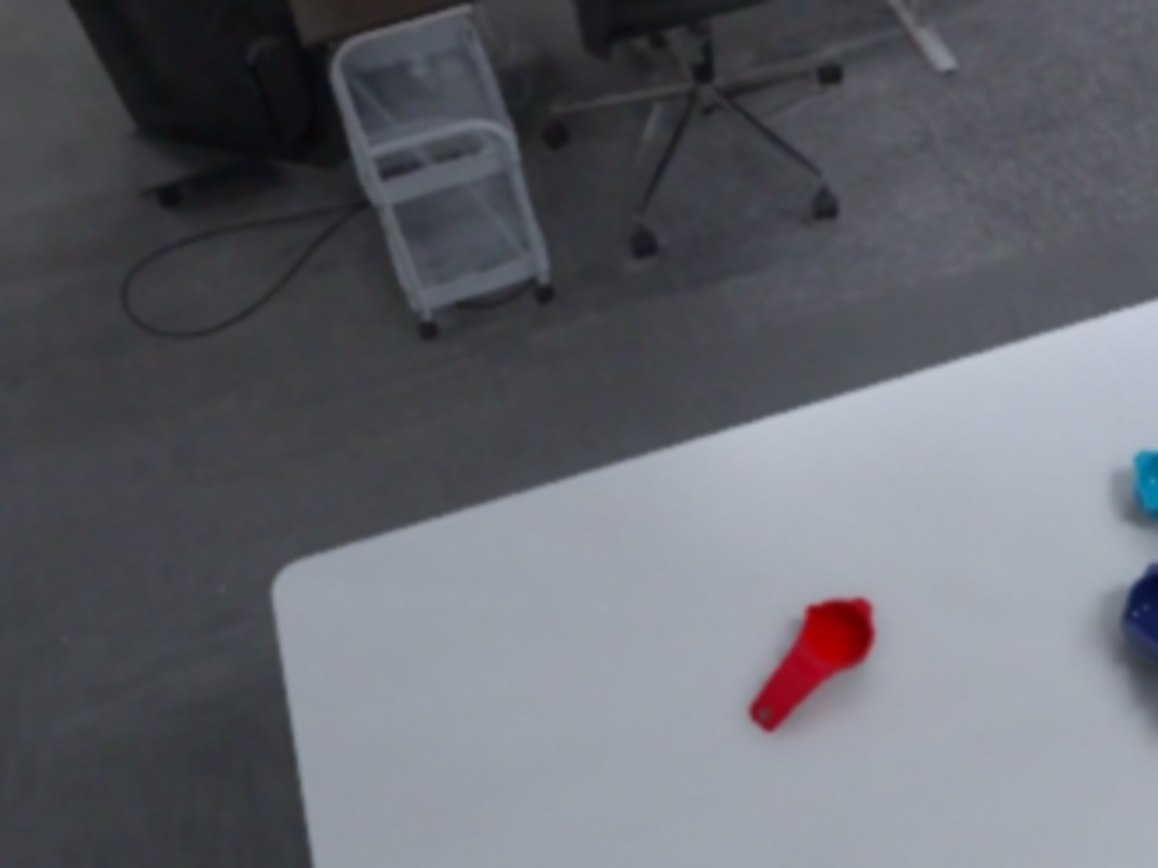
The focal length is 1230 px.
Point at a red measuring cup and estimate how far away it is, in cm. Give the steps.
Location: (834, 628)
Opposite edges: (790, 713), (856, 598)
Size in the image = √((856 − 790)² + (713 − 598)²) = 133 px
Actual size ≈ 11.3 cm
Distance = focal length × actual size / size in the image = 1230 × 11.3 / 133 = 104.5 cm
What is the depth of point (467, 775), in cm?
103.6
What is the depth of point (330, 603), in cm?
113.5
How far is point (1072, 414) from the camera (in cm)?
116.7
